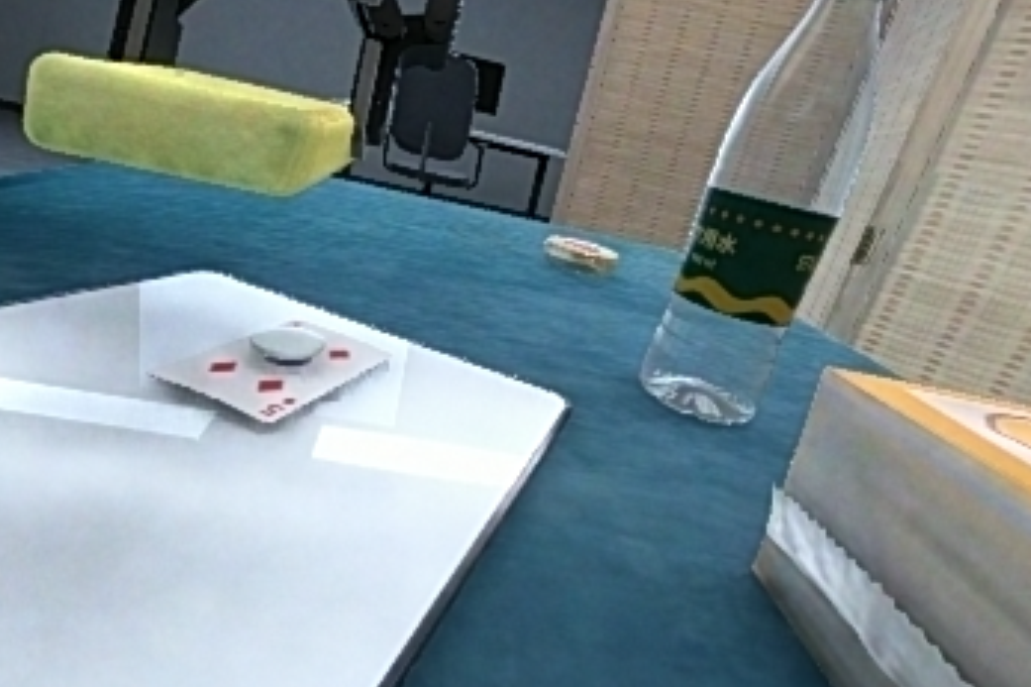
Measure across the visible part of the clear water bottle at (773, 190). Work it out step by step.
Actual span ≈ 6.0 cm
Endpoints: (713, 167), (840, 216)
Span in the image = √((840 - 713)² + (216 - 167)²) = 136 px
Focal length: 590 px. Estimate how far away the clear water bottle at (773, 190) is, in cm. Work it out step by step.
Distance = focal length × actual span / span in the image = 590 × 6.0 / 136 = 26.0 cm
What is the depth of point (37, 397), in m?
0.186
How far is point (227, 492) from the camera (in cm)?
16.5
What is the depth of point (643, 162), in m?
1.246
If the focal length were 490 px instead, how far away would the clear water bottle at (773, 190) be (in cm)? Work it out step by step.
Distance = focal length × actual span / span in the image = 490 × 6.0 / 136 = 21.6 cm
